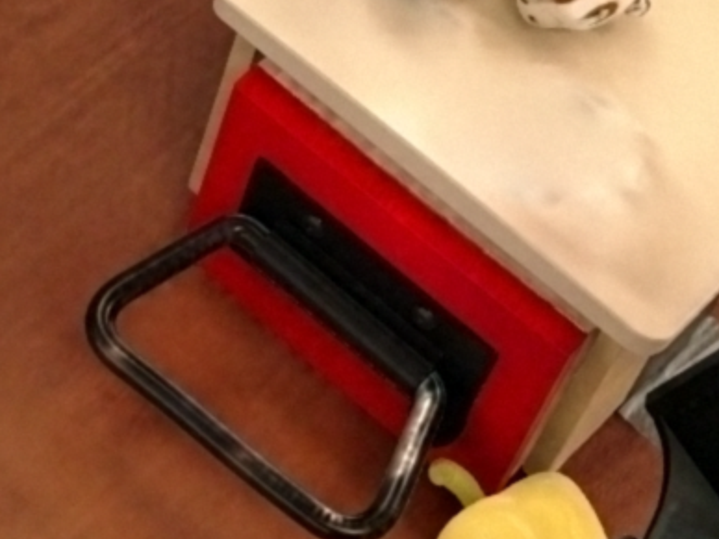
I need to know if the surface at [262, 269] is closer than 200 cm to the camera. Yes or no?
yes
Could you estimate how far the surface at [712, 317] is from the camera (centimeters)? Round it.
82 cm
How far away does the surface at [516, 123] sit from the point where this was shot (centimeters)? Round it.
72 cm
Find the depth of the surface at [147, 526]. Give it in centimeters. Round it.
75 cm
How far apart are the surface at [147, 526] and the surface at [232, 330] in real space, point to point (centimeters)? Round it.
7 cm
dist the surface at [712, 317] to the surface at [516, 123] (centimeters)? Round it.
14 cm
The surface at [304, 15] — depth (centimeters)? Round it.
72 cm
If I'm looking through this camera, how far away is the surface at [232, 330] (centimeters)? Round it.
78 cm
